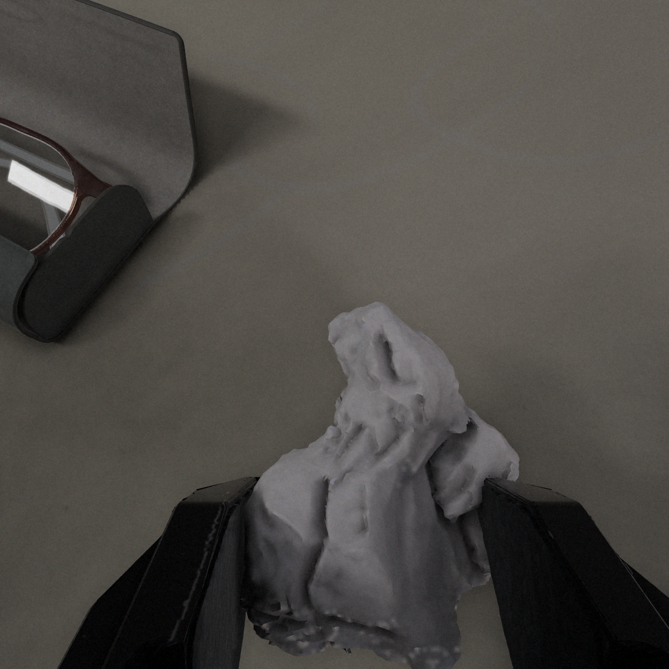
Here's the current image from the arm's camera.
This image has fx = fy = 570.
the surface at (506, 229) camera distance:
8 in
camera range to the surface at (322, 445):
4 in
distance from camera to the surface at (349, 513):
3 in
viewer distance to the surface at (394, 254):
8 in
depth at the surface at (405, 665):
6 in
sensor-to-surface at (360, 359) distance:
4 in
